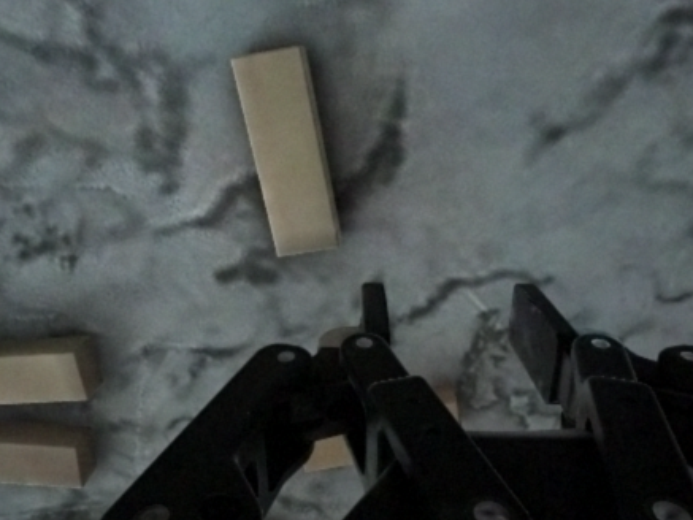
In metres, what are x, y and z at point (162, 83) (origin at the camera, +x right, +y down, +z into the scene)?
(-0.071, -0.068, 0.193)

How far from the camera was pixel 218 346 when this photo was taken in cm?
23.5

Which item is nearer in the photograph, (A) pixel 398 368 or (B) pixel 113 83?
(A) pixel 398 368

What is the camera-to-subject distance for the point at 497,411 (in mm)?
241

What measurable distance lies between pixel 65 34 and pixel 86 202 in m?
0.065

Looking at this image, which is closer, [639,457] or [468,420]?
[639,457]

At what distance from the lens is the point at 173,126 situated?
19.9 centimetres

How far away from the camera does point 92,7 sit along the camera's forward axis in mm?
184

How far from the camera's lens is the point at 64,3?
184 millimetres

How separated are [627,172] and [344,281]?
0.401ft

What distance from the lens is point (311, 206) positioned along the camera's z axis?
192 millimetres

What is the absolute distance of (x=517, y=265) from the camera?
21.3 centimetres

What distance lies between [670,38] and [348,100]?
11.9cm

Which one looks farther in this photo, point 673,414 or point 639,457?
point 673,414

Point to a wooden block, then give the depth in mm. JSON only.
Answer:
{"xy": [38, 462], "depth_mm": 245}

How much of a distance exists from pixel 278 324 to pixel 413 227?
7.5 centimetres

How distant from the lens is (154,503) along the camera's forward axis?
7.7 centimetres

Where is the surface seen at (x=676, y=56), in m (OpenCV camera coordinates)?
(0.121, -0.075, 0.180)
